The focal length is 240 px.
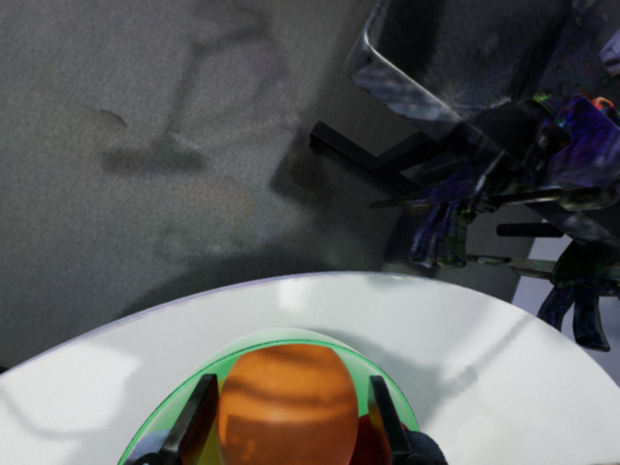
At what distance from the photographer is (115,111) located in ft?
2.671

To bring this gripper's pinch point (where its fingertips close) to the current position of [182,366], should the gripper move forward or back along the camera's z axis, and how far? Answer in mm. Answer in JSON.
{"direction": "forward", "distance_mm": 43}

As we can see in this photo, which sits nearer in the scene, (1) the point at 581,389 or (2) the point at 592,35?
(2) the point at 592,35

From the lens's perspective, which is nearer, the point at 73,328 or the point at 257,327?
the point at 257,327

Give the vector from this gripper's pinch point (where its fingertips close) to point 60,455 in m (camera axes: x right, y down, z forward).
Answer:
(-0.160, 0.072, 0.025)

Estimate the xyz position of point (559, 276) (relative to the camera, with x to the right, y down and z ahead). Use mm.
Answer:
(336, 59, 317)

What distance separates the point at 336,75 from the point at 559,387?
44.42 inches

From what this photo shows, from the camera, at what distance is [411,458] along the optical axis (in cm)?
8.1

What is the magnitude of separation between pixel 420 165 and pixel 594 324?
0.918 m

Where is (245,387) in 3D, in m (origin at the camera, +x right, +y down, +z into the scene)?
(-0.029, 0.069, 0.105)

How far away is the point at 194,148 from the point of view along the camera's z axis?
2.856ft

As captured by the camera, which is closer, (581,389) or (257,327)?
(257,327)

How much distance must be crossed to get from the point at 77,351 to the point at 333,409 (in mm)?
181

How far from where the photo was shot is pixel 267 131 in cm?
93.2

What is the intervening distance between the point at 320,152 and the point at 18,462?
985 millimetres

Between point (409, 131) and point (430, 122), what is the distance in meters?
1.001

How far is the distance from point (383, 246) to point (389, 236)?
0.056 metres

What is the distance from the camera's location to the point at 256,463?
90mm

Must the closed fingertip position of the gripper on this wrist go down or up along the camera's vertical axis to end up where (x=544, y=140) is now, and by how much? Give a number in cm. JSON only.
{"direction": "up", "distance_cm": 16.3}

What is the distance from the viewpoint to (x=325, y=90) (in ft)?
3.243

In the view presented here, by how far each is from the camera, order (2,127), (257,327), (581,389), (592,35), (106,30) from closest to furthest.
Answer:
(257,327) < (592,35) < (581,389) < (2,127) < (106,30)

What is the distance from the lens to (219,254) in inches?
34.89

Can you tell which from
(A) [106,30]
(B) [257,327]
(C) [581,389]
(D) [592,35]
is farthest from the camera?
(A) [106,30]

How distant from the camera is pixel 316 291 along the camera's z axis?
0.201 meters

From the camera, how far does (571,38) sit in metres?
0.205

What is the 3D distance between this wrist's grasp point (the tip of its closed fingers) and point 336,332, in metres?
0.077

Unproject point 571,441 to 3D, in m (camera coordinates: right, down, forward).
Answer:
(0.295, 0.236, 0.267)
